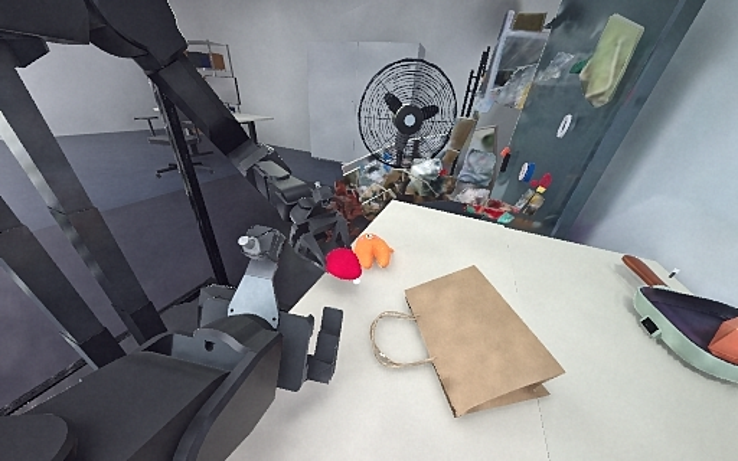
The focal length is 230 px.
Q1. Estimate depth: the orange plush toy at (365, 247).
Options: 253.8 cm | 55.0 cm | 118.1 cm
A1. 55.0 cm

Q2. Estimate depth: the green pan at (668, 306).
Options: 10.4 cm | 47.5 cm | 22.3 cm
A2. 47.5 cm

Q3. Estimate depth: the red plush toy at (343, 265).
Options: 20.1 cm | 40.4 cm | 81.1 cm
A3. 40.4 cm

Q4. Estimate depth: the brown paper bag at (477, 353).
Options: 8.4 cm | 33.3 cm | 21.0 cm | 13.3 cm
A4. 33.3 cm

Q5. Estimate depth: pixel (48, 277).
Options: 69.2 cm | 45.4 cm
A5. 45.4 cm

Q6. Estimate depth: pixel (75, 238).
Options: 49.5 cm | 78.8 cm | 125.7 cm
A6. 49.5 cm

